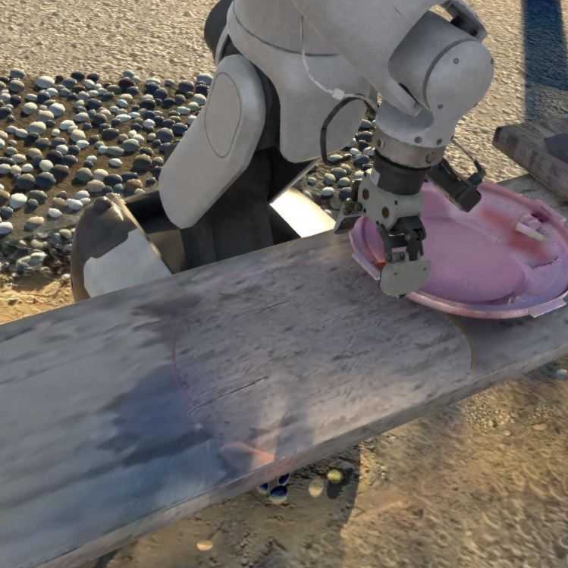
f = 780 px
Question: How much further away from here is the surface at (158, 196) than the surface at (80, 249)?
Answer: about 28 cm

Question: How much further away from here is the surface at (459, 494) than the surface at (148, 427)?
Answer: about 91 cm

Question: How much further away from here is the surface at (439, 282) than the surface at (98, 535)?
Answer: about 33 cm

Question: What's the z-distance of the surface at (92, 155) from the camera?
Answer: about 264 cm

